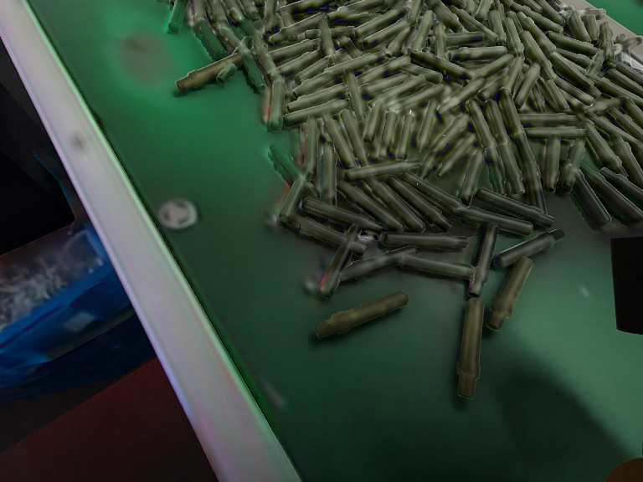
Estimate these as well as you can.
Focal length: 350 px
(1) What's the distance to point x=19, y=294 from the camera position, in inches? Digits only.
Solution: 23.2
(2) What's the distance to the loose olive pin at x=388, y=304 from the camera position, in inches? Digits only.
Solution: 4.7
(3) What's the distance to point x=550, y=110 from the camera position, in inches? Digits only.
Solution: 6.7
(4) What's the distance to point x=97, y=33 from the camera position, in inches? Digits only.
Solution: 6.8
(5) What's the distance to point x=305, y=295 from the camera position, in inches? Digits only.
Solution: 4.9
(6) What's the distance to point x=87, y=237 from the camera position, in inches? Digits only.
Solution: 25.4
